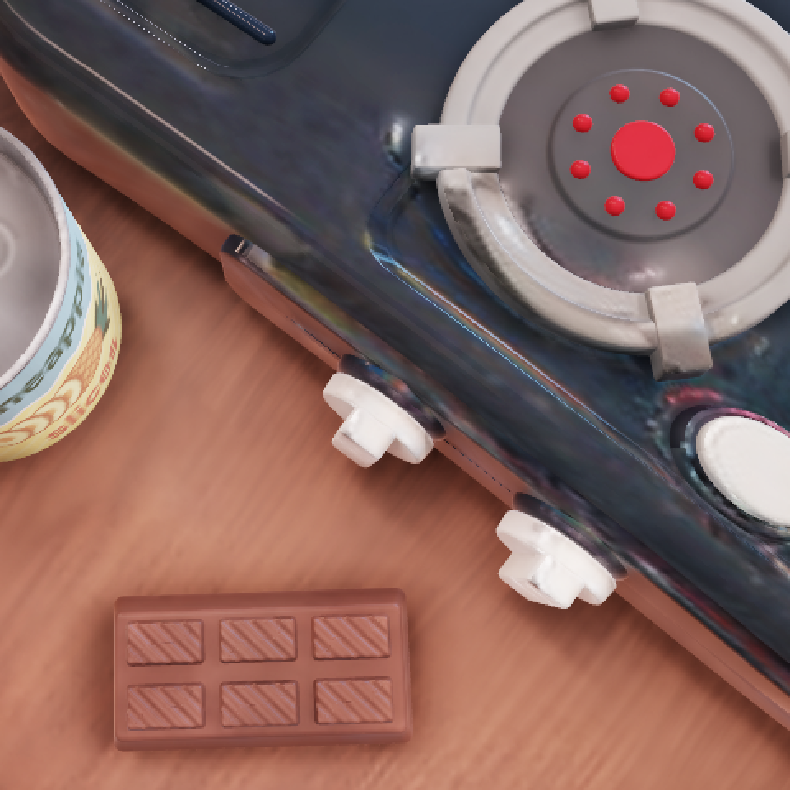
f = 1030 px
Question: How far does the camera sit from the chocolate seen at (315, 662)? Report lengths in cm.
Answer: around 22.6 centimetres

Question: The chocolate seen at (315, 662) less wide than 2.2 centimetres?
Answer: no

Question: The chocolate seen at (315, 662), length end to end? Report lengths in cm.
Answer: around 6.5 centimetres

